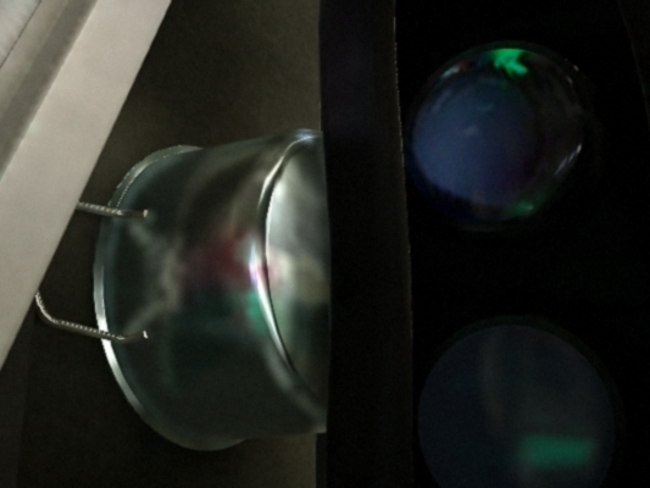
farther item, the surface at 281,114 vs the surface at 457,460: the surface at 281,114
the surface at 378,356 depth estimate: 7 inches
estimated depth of the surface at 468,447: 7 inches
range the surface at 218,467 to the surface at 468,447: 3 inches
